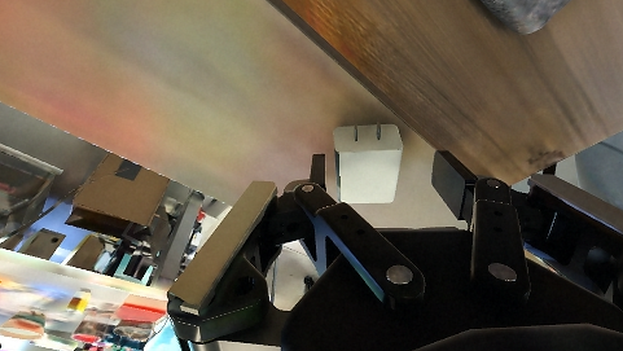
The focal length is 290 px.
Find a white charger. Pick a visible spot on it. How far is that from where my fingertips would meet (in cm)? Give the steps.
Where the fingertips would meet: pixel (376, 164), depth ≈ 17.2 cm
White charger: pixel (365, 150), depth ≈ 15.7 cm
Ahead = object depth - fingertip depth = 15.7 - 17.2 = -1.5 cm
Right of the fingertips ≈ -0.9 cm
Down from the fingertips ≈ -0.8 cm
Distance = √(ahead² + right² + down²) = √((-1.5)² + (-0.9)² + (-0.8)²) = 1.9 cm
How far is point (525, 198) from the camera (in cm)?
11.7
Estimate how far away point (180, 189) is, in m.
1.495
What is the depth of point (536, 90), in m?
0.307
